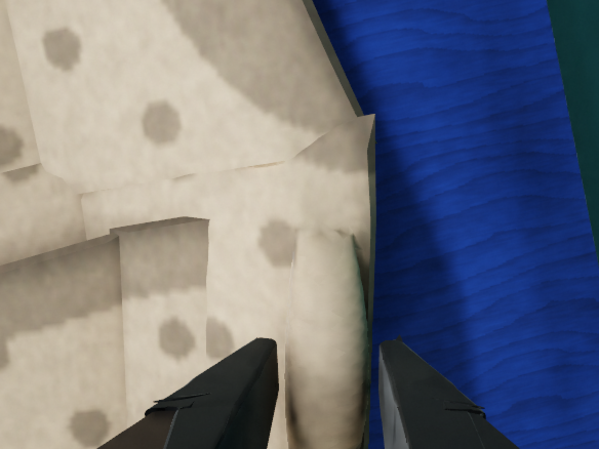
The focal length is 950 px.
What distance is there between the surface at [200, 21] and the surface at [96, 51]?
I get 1 in.
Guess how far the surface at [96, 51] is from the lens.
7 in or so.
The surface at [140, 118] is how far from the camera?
7 in.
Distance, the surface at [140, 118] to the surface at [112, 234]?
I get 1 in.
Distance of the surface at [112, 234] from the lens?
It's 8 in away.
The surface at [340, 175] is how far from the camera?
Maybe 7 in.
